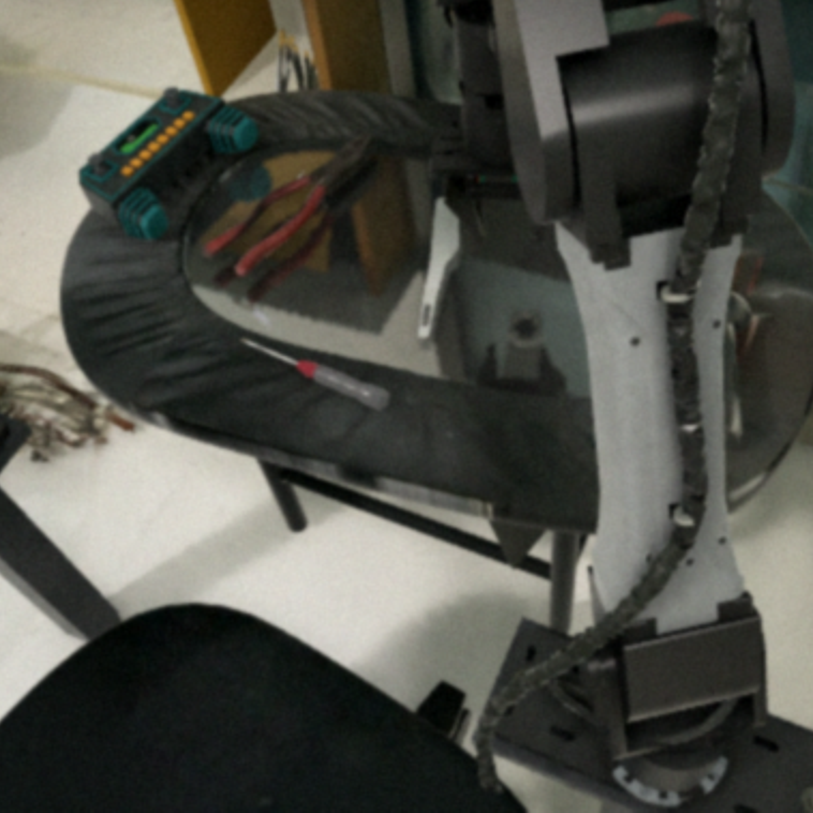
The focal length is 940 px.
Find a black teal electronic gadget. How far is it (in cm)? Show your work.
Position in the image: (168, 151)
Edge pixels: (103, 216), (224, 98)
Apparent span = √((224 − 103)² + (216 − 98)²) = 169 px
Physical span ≈ 16.2 cm
Depth = focal length × physical span / apparent span = 940 × 16.2 / 169 = 90.1 cm
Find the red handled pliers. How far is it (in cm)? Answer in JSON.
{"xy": [322, 179], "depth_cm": 86.2}
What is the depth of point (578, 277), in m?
0.37
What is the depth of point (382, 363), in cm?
75.5
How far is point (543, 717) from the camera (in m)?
0.56
